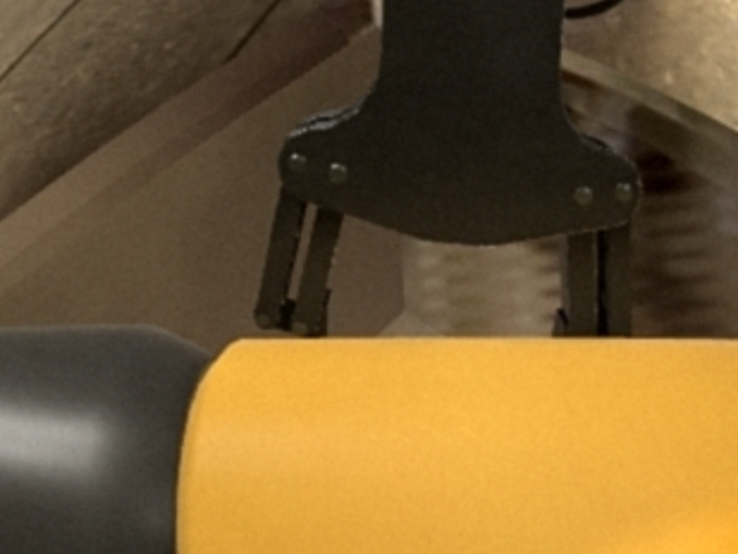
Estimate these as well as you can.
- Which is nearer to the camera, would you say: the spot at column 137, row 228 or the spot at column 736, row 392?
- Between the spot at column 736, row 392 and the spot at column 137, row 228, the nearer to the camera turns out to be the spot at column 736, row 392.
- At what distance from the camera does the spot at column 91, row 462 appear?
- The distance from the camera to the spot at column 91, row 462 is 14.9 cm.
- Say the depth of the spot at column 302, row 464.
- The spot at column 302, row 464 appears at a camera distance of 15.0 cm.
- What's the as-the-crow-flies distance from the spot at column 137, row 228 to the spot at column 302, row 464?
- In the real scene, the spot at column 137, row 228 and the spot at column 302, row 464 are separated by 12.9 cm, point to point.
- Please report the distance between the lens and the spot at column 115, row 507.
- The camera is separated from the spot at column 115, row 507 by 14.8 cm.
